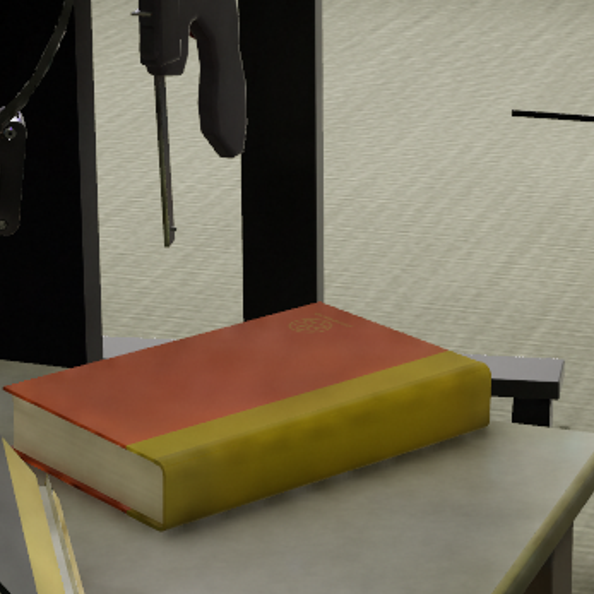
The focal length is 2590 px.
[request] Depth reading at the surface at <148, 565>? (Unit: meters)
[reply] Approximately 1.38m
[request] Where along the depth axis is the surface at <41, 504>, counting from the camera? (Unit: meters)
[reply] Approximately 1.33m
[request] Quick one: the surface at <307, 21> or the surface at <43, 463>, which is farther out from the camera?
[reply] The surface at <307, 21>
